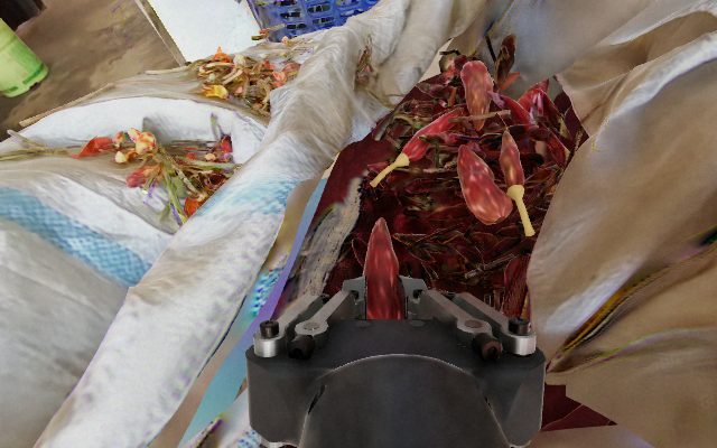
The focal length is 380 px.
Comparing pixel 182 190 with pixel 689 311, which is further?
pixel 182 190

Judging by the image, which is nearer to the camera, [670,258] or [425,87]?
[670,258]

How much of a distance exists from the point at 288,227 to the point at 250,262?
0.329 ft

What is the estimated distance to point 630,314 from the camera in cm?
17.5

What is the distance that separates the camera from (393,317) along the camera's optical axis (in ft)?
0.67

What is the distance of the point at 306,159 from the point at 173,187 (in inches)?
4.91

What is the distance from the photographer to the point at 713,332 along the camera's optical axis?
13.7cm

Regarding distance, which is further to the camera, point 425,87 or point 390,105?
point 425,87

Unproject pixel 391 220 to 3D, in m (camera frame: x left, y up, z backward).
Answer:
(-0.028, 0.003, -0.324)

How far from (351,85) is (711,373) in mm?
267

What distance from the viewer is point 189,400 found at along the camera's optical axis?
192 millimetres

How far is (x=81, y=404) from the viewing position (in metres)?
0.12

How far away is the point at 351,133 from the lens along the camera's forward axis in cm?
26.0

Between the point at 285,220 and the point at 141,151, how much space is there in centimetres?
12.1

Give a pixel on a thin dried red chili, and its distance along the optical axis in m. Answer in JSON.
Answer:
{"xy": [418, 148], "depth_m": 0.289}

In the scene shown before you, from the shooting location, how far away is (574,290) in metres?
0.18

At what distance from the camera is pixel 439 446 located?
6.2 centimetres

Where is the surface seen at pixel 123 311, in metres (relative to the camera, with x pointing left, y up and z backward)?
(0.083, -0.031, -0.135)
